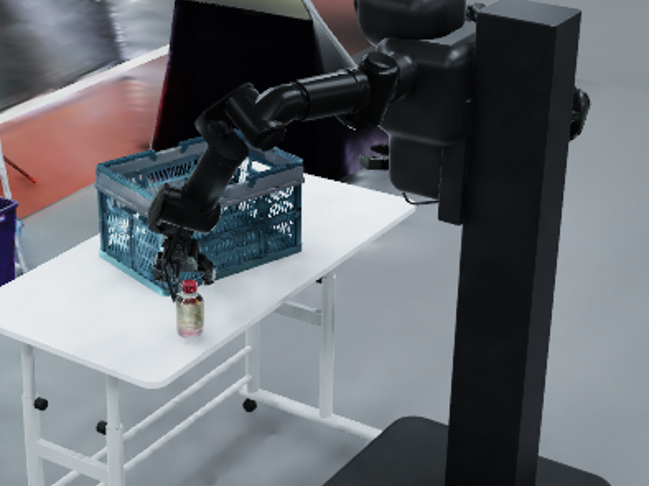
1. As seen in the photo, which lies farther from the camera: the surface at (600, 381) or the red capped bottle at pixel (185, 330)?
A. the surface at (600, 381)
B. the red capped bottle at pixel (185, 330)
A
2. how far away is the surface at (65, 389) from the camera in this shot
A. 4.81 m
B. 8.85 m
A
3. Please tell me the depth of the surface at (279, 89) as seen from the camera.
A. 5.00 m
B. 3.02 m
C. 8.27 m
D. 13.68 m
B
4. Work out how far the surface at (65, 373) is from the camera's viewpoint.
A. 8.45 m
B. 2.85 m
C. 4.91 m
C
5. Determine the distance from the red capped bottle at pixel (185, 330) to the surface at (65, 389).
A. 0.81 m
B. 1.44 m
B
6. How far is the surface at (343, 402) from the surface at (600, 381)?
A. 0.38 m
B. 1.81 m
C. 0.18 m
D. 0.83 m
D
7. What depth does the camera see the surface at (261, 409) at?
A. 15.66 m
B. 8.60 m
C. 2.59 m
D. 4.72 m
D
